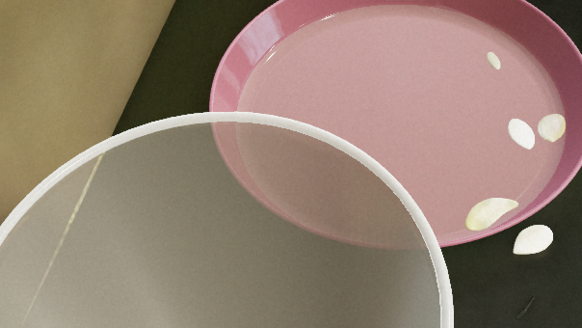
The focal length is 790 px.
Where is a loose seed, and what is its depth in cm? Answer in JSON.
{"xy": [531, 238], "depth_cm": 34.8}
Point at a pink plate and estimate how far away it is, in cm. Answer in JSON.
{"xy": [410, 92], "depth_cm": 41.0}
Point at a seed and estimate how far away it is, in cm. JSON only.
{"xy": [490, 211], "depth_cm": 35.8}
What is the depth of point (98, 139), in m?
0.412
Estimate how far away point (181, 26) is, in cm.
47.4
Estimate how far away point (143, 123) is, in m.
0.427
